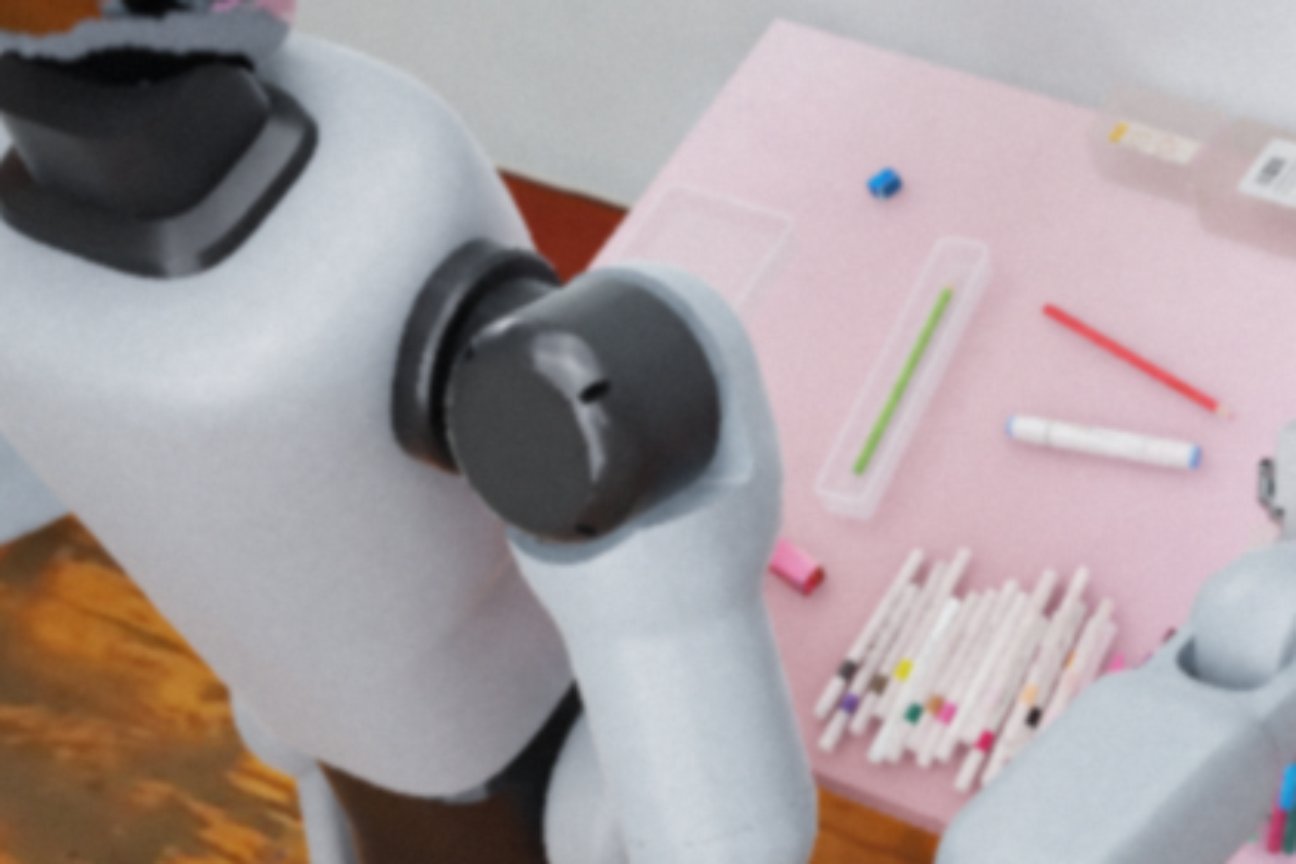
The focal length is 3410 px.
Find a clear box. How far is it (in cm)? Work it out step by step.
Location: (1137, 137)
Opposite edges: (1135, 194), (1166, 92)
Span in the image = sqrt((1166 - 1135)^2 + (194 - 92)^2) = 107 px
True span ≈ 7.2 cm
Distance = focal length * true span / span in the image = 3410 * 7.2 / 107 = 229.5 cm
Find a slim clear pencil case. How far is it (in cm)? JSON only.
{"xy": [936, 359], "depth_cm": 226.7}
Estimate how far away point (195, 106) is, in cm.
141.6
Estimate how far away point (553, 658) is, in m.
1.705
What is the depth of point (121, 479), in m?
1.481
